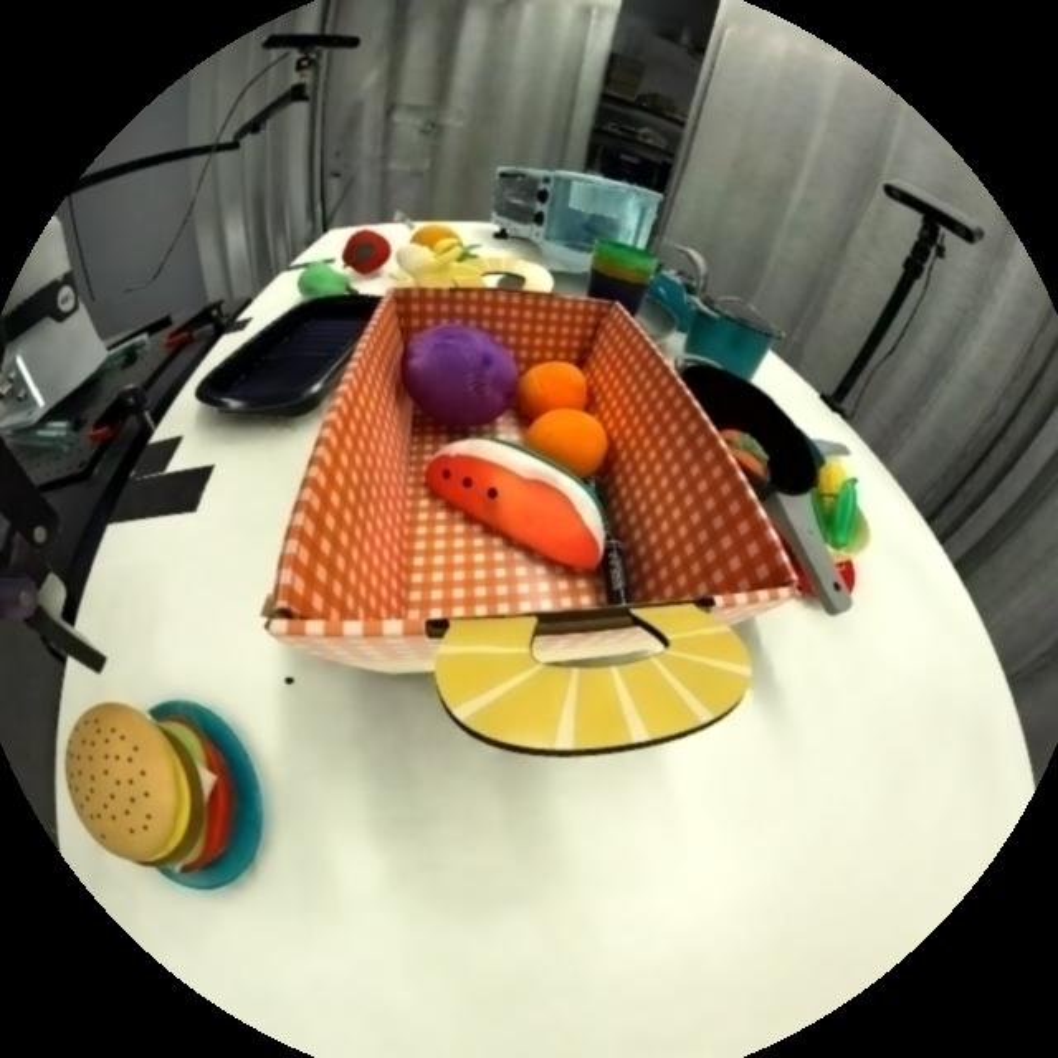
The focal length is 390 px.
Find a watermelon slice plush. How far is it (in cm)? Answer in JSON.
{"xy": [495, 473], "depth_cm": 22.0}
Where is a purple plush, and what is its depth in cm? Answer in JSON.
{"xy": [467, 377], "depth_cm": 22.6}
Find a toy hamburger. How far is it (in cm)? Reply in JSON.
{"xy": [162, 781], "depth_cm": 7.7}
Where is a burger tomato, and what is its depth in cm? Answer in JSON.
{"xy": [222, 827], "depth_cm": 9.7}
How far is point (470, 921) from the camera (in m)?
0.11
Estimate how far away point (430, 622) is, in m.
0.10
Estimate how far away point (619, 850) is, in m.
0.14
